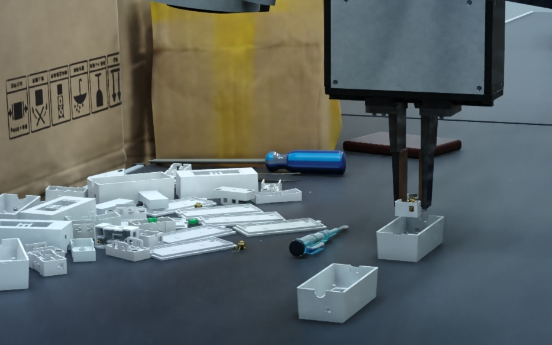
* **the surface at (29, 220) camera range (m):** 1.36
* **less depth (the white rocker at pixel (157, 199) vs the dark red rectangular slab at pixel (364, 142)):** white rocker
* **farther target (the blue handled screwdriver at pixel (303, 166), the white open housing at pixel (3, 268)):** blue handled screwdriver
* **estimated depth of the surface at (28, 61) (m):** 1.52
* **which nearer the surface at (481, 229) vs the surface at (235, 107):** surface at (481, 229)
